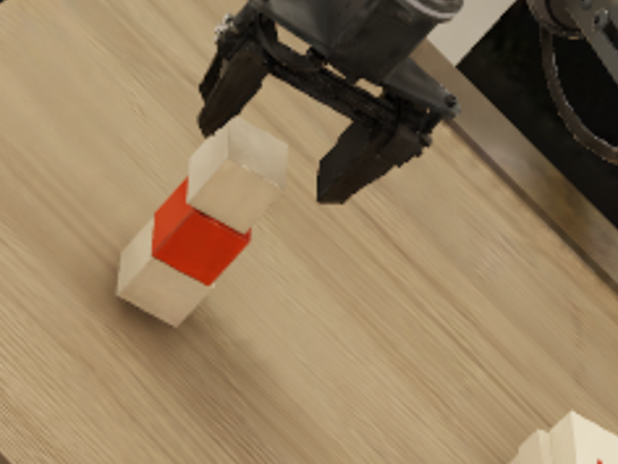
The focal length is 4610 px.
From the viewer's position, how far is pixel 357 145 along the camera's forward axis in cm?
186.9

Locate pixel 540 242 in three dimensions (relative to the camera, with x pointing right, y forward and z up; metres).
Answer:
(0.108, 2.141, -0.005)

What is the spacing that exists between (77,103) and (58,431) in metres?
0.20

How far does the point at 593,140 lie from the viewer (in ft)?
5.73

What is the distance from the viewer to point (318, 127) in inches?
82.42

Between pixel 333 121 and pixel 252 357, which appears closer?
pixel 252 357

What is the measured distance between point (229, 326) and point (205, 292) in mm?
43

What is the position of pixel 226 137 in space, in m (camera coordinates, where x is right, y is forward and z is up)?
(-0.034, 1.883, 0.038)

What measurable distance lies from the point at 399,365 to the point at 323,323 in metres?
0.04

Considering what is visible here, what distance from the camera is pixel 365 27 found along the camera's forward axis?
182.6 cm

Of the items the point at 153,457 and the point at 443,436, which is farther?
the point at 443,436

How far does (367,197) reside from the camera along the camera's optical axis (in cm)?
208.1

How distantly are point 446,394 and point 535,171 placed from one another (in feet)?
0.63

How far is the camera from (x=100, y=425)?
1.86 meters

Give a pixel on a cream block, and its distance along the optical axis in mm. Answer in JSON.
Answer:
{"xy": [247, 155], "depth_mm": 1880}

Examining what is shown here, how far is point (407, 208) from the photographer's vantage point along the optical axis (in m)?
2.09

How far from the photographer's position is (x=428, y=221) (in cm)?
209.7

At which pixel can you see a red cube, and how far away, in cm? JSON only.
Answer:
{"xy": [208, 245], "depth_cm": 189.8}
